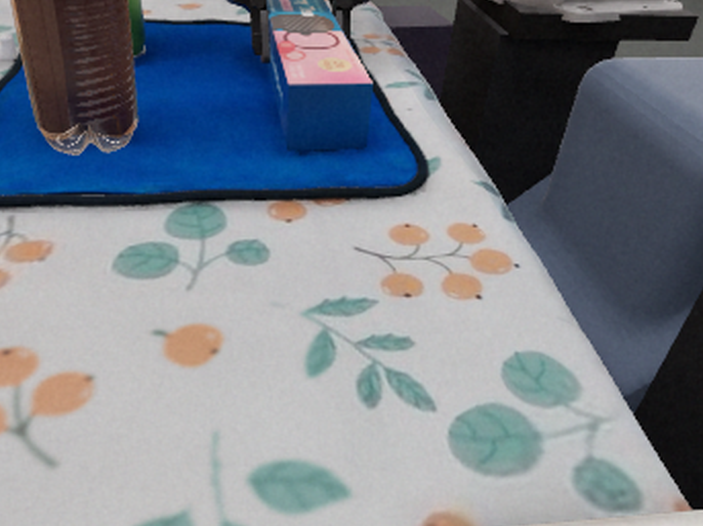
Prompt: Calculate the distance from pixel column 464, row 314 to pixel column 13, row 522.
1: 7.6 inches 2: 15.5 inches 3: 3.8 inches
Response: 1

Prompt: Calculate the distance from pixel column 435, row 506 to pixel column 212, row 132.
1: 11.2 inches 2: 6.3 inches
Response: 1

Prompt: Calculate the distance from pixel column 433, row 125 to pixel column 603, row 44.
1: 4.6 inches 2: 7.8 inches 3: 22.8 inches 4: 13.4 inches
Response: 4

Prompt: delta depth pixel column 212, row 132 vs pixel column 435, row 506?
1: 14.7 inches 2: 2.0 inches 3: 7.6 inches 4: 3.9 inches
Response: 3

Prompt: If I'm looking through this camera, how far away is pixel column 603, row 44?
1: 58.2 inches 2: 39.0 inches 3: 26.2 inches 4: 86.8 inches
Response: 3

